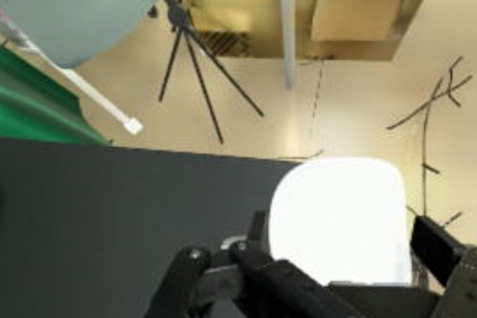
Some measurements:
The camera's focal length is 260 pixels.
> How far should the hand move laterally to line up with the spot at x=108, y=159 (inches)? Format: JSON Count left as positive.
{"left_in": 11.6}
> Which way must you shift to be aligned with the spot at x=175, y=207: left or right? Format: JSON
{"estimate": "left"}
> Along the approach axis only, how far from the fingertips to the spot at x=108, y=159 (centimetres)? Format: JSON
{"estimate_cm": 21.6}
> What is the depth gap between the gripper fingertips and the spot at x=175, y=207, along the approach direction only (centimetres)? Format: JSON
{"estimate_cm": 18.1}
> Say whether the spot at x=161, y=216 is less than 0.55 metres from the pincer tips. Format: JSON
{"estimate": true}
